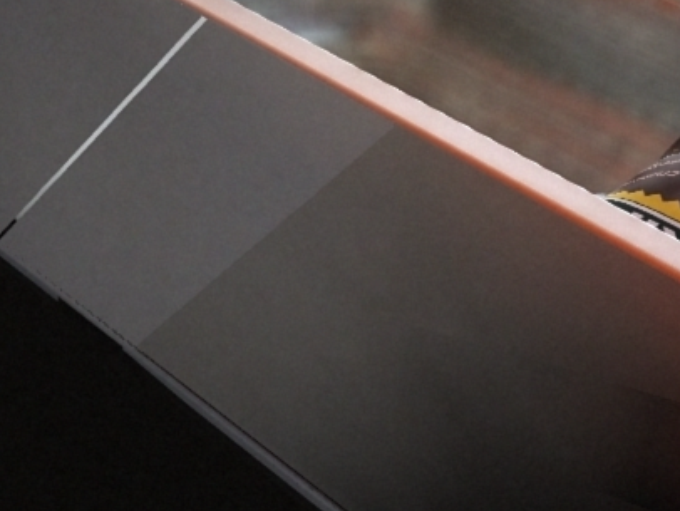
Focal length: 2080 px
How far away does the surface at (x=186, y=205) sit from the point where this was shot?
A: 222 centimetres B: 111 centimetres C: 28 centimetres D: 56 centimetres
D: 56 centimetres
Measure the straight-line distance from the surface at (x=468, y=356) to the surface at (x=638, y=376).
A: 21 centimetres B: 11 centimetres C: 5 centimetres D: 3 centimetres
C: 5 centimetres
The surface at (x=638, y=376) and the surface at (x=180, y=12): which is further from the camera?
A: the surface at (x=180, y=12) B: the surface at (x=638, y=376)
A: the surface at (x=180, y=12)
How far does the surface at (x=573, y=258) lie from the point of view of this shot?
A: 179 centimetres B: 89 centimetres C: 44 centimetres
C: 44 centimetres
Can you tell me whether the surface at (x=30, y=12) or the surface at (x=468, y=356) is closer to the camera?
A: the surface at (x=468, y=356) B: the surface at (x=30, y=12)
A: the surface at (x=468, y=356)
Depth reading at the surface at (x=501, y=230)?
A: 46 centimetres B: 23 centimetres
A: 46 centimetres
